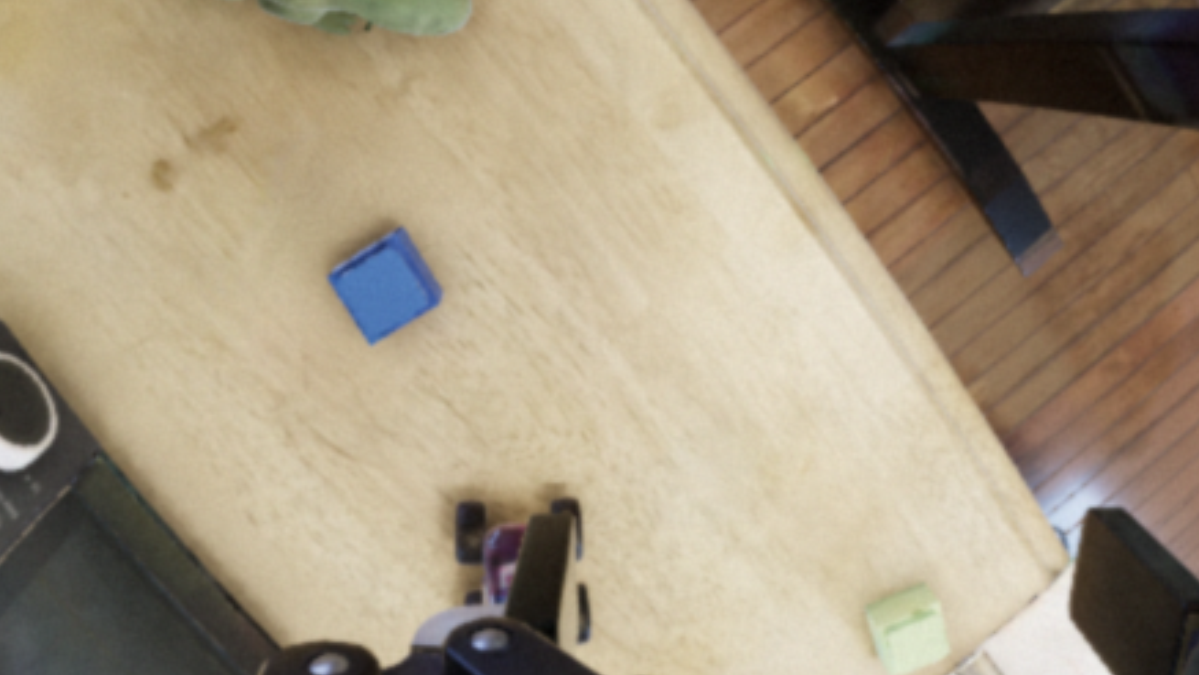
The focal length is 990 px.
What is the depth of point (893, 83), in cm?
113.4
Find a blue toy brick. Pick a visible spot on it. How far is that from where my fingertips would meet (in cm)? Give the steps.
Where the fingertips would meet: at (823, 531), depth ≈ 17.3 cm
Blue toy brick: at (369, 281), depth ≈ 34.9 cm
Forward = object depth - fingertip depth = 34.9 - 17.3 = 17.6 cm
Right of the fingertips ≈ -14.0 cm
Down from the fingertips ≈ -7.5 cm
Straight-line distance = sqrt(forward^2 + right^2 + down^2) = sqrt(17.6^2 + (-14.0)^2 + (-7.5)^2) = 23.7 cm
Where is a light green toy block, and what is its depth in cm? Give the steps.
Pixel: (909, 632)
Edges: (894, 593), (923, 666)
Size in the image = sqrt((923 - 894)^2 + (666 - 593)^2) = 79 px
Actual size ≈ 3.8 cm
Depth = focal length * actual size / size in the image = 990 * 3.8 / 79 = 47.6 cm
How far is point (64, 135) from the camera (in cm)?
32.9
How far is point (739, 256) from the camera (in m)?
0.391
